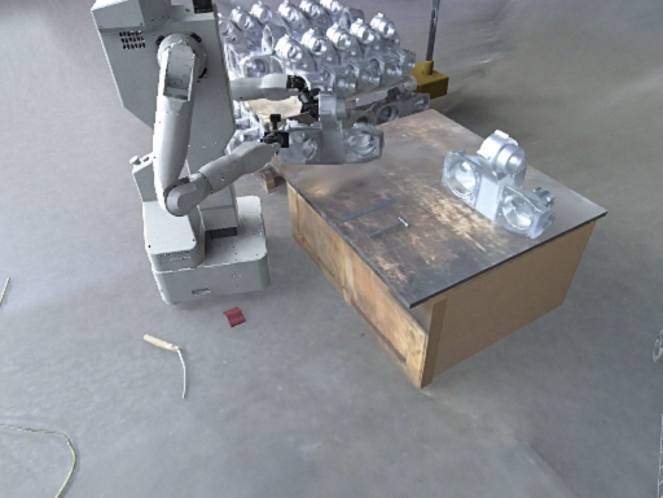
Which is farther out, the spot at (115, 70) or the silver metal casting @ (333, 142)? Answer in a sentence.

My answer is the silver metal casting @ (333, 142).

Need depth of the spot at (281, 60) from the camera. Answer in a sentence.

I'd say 2.75 m.

In this picture, how far from the camera is the spot at (249, 99)? Answer in a sentence.

I'd estimate 2.26 m.

Of the spot at (311, 14) and the spot at (209, 215), which one is farther from the camera? Answer in a sentence.

The farther one is the spot at (311, 14).

Estimate the distance that separates the silver metal casting @ (333, 142) and the spot at (281, 60). Answer in a sentence.

It comes to 0.92 m.

I need to know: is the spot at (210, 210) over 4 m from the camera? (yes/no)

no

